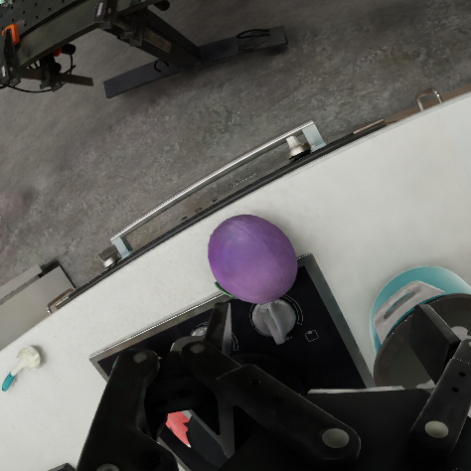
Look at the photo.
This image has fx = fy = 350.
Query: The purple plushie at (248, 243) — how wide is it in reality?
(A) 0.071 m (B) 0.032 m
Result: (A)
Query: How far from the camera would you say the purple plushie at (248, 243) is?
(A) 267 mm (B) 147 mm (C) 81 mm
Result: (A)
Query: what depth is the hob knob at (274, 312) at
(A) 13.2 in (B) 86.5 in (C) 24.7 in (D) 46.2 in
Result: (A)
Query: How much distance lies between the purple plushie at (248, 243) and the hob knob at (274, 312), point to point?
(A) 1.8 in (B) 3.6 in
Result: (B)
